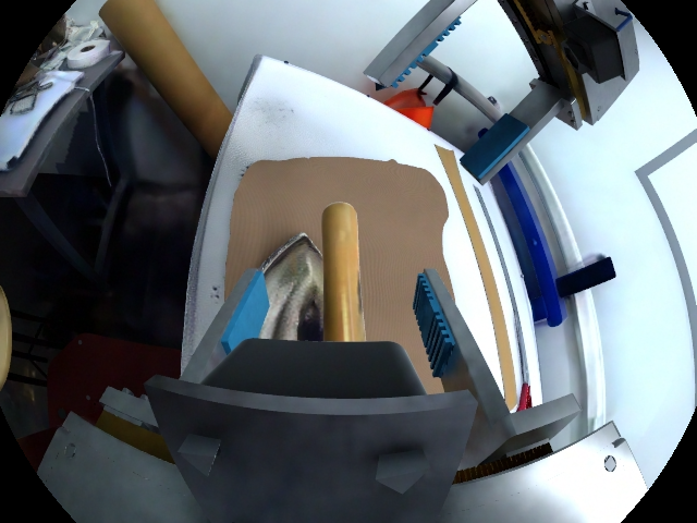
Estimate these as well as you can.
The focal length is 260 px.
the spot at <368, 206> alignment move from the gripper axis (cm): 3.4 to the right; 4.0 down
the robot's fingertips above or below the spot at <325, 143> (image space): below
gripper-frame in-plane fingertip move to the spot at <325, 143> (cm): 3.5 to the left; 5.0 up
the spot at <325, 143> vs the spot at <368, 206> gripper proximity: spot at <368, 206>
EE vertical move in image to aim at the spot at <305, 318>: down
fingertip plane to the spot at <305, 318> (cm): 6.2
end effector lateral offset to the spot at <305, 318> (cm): 3.2 to the left
